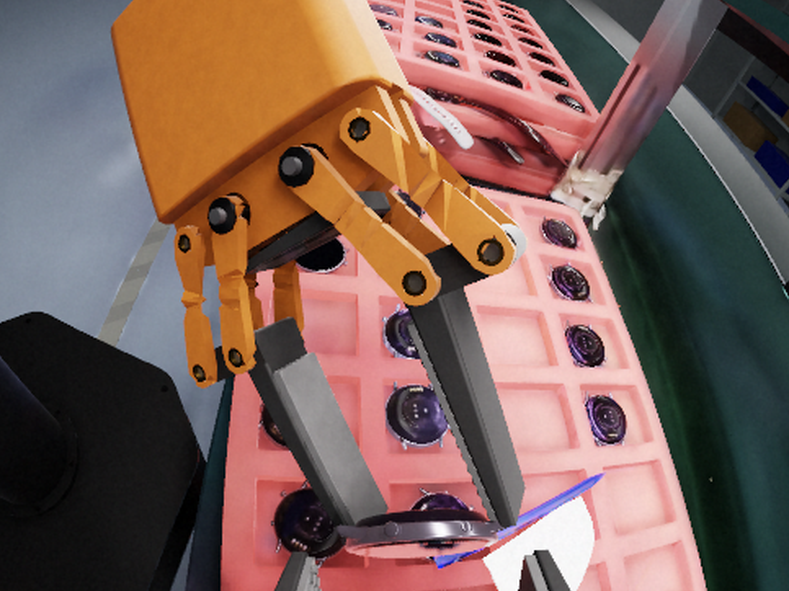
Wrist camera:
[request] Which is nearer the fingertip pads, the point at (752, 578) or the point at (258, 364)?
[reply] the point at (258, 364)
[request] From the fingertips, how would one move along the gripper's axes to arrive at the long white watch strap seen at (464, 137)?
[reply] right 51 millimeters, up 194 millimeters and forward 338 millimeters
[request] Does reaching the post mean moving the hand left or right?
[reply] right
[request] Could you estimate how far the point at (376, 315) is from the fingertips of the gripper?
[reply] 218 millimeters
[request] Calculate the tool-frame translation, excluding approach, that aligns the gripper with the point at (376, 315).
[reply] left 26 millimeters and up 40 millimeters
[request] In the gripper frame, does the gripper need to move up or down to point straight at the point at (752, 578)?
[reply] down
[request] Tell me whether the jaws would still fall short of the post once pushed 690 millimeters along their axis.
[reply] no
